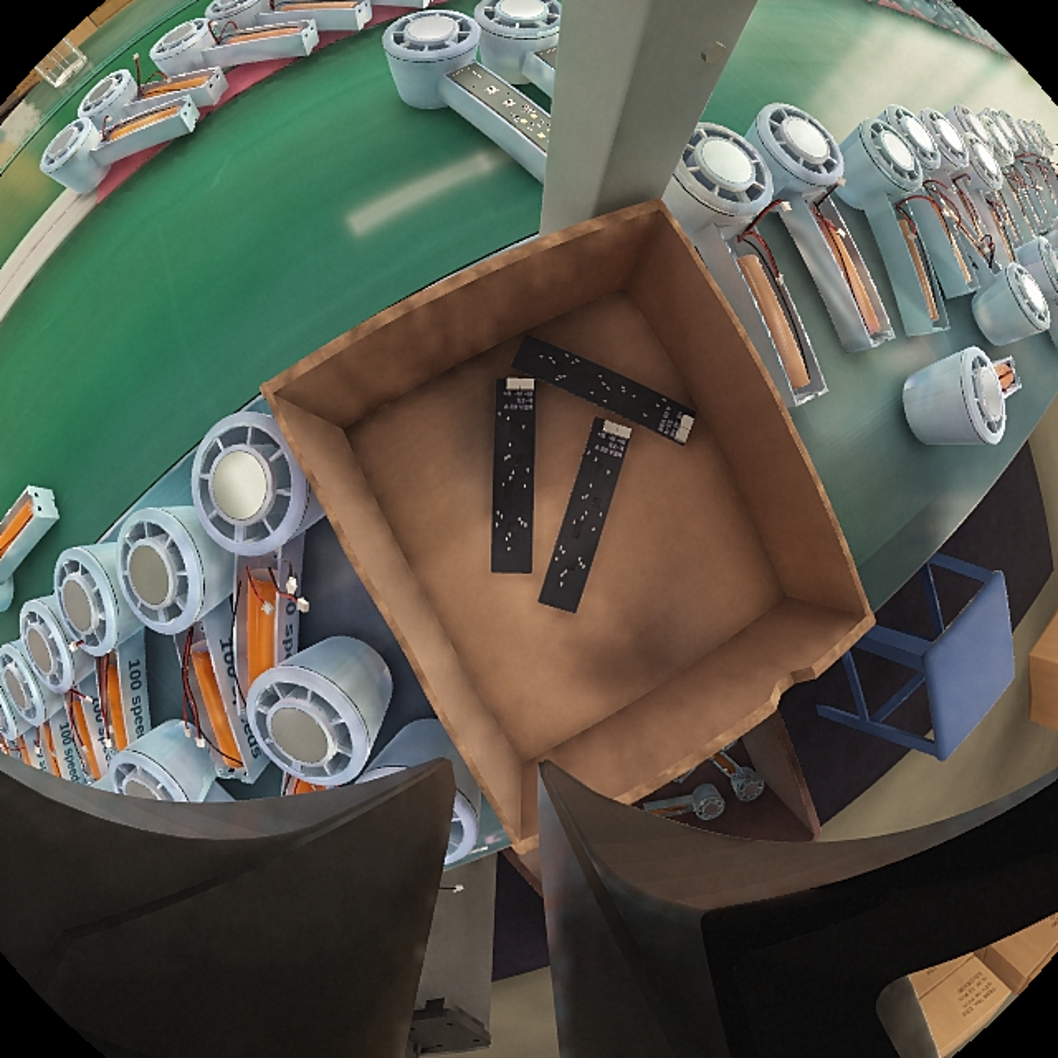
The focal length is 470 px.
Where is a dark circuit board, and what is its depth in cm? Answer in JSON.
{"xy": [586, 541], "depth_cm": 22.1}
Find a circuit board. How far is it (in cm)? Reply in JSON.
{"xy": [519, 457], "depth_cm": 21.9}
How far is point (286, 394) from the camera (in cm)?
15.3
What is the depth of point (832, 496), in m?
0.23
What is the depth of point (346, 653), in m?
0.20
